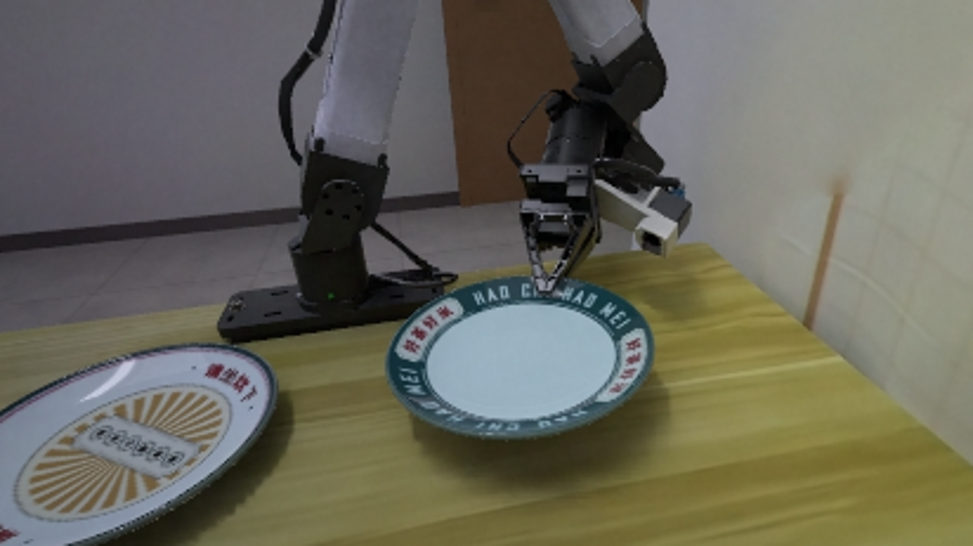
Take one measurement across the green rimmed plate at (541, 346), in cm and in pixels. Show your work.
Physical size ≈ 18.4 cm
Edges: (385, 356), (654, 356)
Size in the image = 654 − 385 = 269 px
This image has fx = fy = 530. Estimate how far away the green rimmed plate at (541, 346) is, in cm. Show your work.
Depth = focal length × physical size / size in the image = 530 × 18.4 / 269 = 36.3 cm
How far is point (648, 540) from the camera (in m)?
0.292
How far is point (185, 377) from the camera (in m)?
0.405
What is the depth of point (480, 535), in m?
0.297
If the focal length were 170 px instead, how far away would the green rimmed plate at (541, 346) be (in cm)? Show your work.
Depth = focal length × physical size / size in the image = 170 × 18.4 / 269 = 11.6 cm
